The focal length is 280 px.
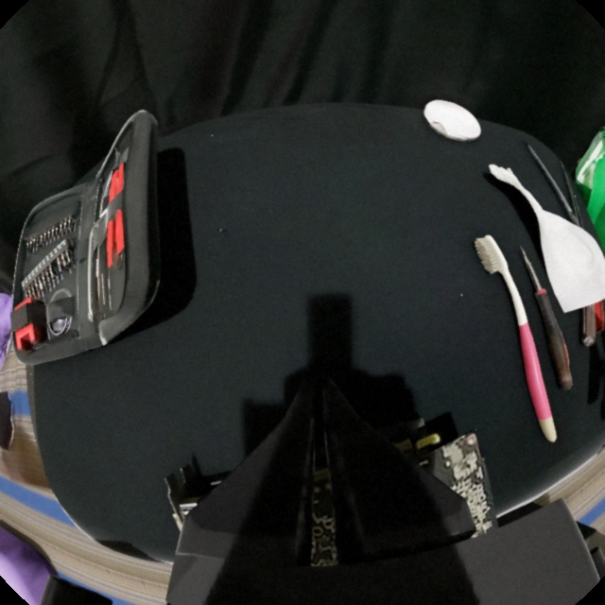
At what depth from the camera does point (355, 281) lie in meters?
0.184

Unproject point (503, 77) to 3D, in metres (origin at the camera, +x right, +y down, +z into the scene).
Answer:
(0.232, -0.260, 0.189)

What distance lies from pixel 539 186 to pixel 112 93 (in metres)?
0.445

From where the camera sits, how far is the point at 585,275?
161 millimetres

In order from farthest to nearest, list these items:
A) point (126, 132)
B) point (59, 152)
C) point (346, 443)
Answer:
point (59, 152) > point (126, 132) > point (346, 443)

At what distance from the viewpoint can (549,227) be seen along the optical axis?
184 millimetres

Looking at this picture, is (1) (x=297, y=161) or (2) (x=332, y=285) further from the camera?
(1) (x=297, y=161)

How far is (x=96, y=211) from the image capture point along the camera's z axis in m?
0.189

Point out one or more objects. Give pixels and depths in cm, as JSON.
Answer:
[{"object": "silver hex key", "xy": [92, 319], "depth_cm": 16.9}, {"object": "small precision screwdriver", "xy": [550, 322], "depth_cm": 16.0}]

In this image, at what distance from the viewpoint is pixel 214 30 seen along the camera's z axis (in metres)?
0.145

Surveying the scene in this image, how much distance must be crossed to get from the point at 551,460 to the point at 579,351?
0.099m

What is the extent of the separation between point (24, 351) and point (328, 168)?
0.310m

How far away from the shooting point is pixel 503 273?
0.176 meters

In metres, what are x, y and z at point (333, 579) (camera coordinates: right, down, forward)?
(0.004, 0.039, 0.025)

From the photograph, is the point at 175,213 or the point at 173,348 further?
the point at 175,213

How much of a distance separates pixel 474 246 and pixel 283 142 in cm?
18.3

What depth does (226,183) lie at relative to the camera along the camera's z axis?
21.0 centimetres

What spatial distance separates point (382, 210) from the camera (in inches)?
7.82
